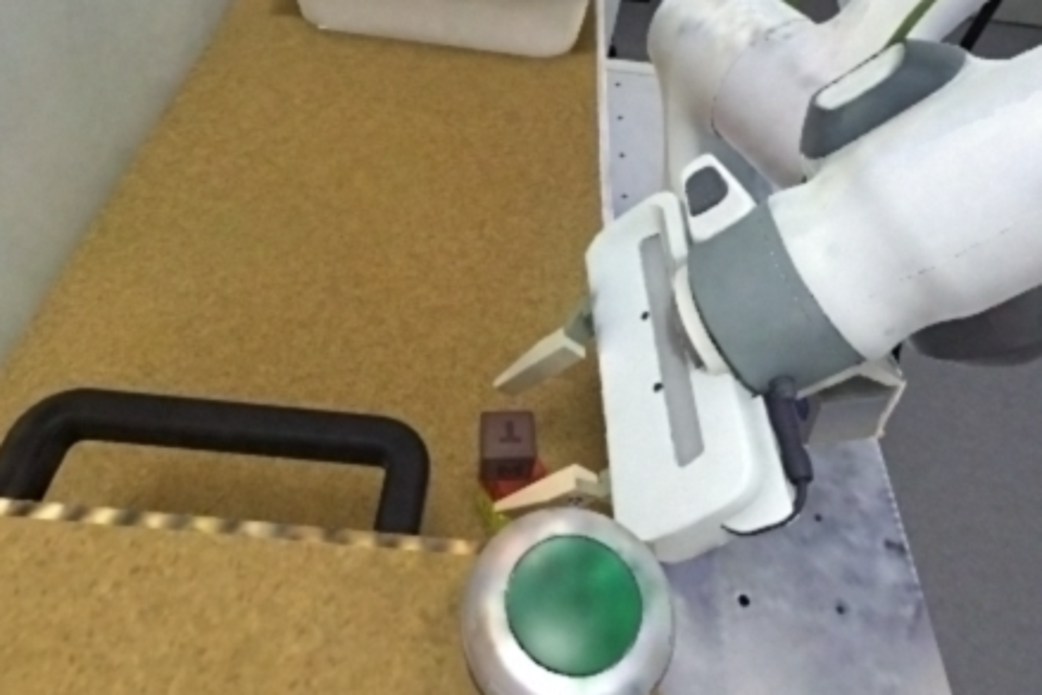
**Question:** Give me the width of the green disc located at <581, 615>, please. Measure in mm. Leave out the unit.
**Answer:** 43

**Question:** Which is the more faraway one, the green disc located at <581, 615> or the small dark purple block located at <510, 441>?
**Answer:** small dark purple block

**Question:** Which is closest to the camera between the black handle located at <372, 434> and the green-topped push button located at <524, 693>?
**Answer:** green-topped push button

